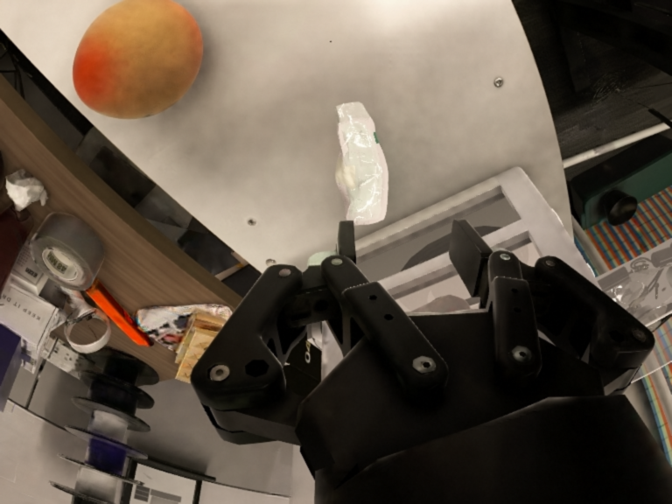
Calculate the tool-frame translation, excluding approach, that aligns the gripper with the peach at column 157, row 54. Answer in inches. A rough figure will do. 5 in to the left, then 4 in up.
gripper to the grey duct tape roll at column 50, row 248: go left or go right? Left.
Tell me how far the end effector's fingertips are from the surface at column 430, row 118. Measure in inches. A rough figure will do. 4 in.
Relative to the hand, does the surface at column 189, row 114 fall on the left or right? Left.
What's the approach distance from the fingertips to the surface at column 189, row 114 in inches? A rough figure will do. 3 in.
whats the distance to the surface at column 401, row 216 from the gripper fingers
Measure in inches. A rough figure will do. 5 in.
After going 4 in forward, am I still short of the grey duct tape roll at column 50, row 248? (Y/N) Y.
